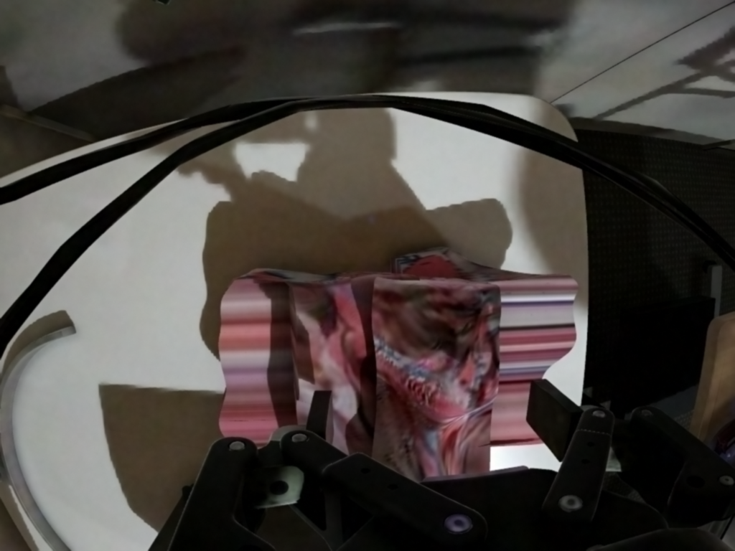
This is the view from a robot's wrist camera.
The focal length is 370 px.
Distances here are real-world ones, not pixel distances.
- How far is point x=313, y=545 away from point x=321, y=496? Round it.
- 17 cm
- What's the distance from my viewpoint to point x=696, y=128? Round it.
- Around 86 cm.
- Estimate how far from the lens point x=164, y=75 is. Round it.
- Roughly 48 cm from the viewpoint.
